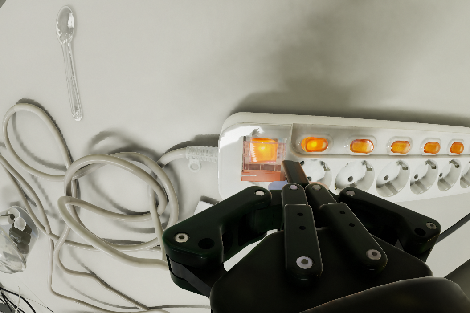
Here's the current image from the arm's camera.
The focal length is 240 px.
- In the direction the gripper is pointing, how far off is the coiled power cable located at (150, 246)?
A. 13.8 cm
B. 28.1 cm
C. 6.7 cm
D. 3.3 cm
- D.
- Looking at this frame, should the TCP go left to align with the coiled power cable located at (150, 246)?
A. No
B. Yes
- B.
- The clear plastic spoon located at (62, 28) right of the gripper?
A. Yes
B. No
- B.
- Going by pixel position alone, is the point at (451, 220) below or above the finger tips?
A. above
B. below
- B.
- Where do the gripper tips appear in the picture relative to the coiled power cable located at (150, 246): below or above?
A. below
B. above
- B.
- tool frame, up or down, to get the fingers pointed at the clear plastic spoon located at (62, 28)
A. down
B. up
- B.
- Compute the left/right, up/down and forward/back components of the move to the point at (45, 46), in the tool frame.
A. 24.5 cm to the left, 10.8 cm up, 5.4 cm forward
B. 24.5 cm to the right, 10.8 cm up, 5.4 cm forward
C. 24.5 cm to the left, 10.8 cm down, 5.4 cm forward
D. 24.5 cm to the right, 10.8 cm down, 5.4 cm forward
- A.
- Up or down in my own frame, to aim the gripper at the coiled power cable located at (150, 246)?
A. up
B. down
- B.
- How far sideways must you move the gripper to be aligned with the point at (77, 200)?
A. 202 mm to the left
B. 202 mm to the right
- A.
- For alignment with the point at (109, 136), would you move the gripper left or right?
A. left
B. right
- A.
